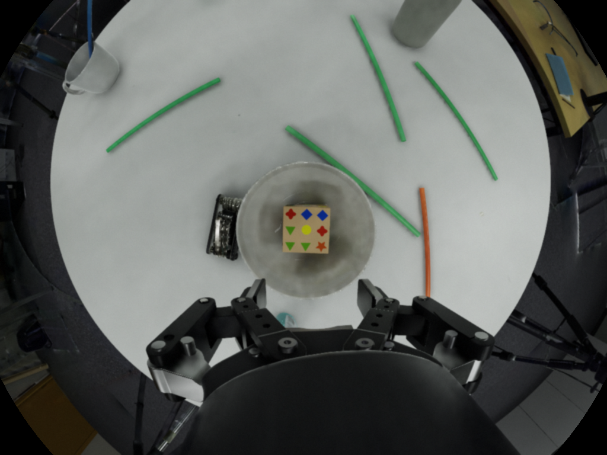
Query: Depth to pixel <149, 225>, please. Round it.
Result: ~33 cm
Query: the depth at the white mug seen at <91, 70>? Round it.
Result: ~21 cm
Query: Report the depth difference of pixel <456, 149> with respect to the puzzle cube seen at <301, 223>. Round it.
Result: ~5 cm
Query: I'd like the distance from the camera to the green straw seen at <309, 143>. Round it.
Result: ~31 cm
